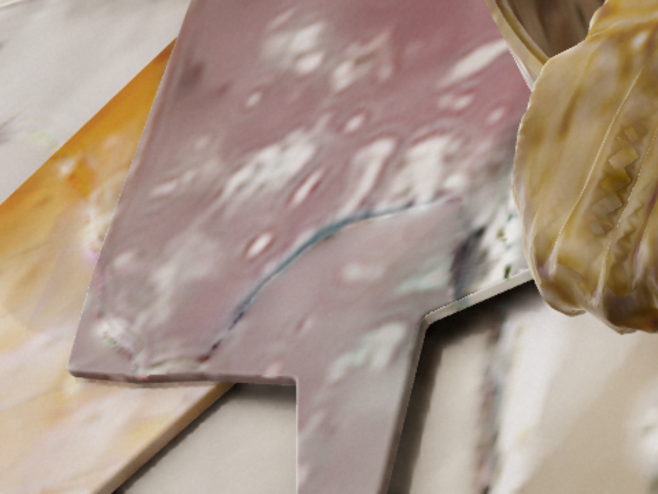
Operator: Need depth of pixel (169, 382) from the camera. Use millimeters. Return JSON.
Robot: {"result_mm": 525}
Operator: Is pixel (591, 246) nearer than 700 mm to the camera or not? Return JSON.
Robot: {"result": true}
Operator: From the camera's viewpoint, is pixel (13, 45) closer in than pixel (484, 343)? Return JSON.
Robot: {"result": false}
Operator: Depth reading at pixel (151, 213) (millimeters)? Return JSON.
Robot: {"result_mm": 561}
Operator: Pixel (40, 351) is how far from the camera (millimeters)? Return JSON.
Robot: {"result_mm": 553}
Operator: Need depth of pixel (314, 395) from the camera. Use millimeters. Return JSON.
Robot: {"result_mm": 499}
Operator: Tell me the distance between pixel (151, 213) and pixel (314, 395). Use millimeters. Return JSON.
Robot: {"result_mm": 73}
